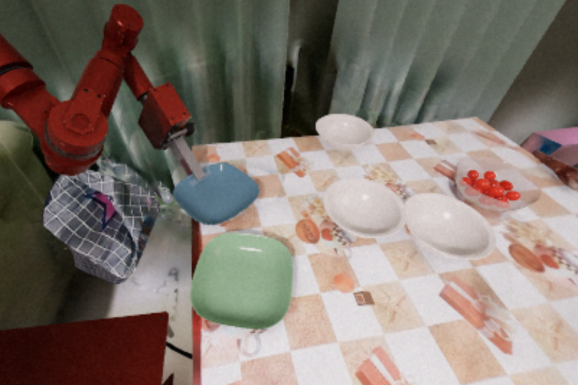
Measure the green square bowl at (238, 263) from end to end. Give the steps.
Physical size ≈ 14.6 cm
Endpoints: (194, 273), (292, 287)
Apparent size = √((292 - 194)² + (287 - 273)²) = 99 px
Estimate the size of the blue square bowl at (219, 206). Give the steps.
Physical size ≈ 14.5 cm
Endpoints: (186, 213), (244, 174)
Apparent size = √((244 - 186)² + (213 - 174)²) = 70 px
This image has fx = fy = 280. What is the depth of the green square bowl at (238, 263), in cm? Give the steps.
Depth = focal length · physical size / apparent size = 280 · 14.6 / 99 = 41.3 cm
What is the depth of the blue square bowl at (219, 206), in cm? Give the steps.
Depth = focal length · physical size / apparent size = 280 · 14.5 / 70 = 58.0 cm
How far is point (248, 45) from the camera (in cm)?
87.3
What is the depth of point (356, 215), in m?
0.52
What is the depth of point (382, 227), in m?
0.49
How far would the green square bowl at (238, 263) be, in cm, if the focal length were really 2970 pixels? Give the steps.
Depth = focal length · physical size / apparent size = 2970 · 14.6 / 99 = 438.0 cm
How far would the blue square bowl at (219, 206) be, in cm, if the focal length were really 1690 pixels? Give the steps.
Depth = focal length · physical size / apparent size = 1690 · 14.5 / 70 = 350.1 cm
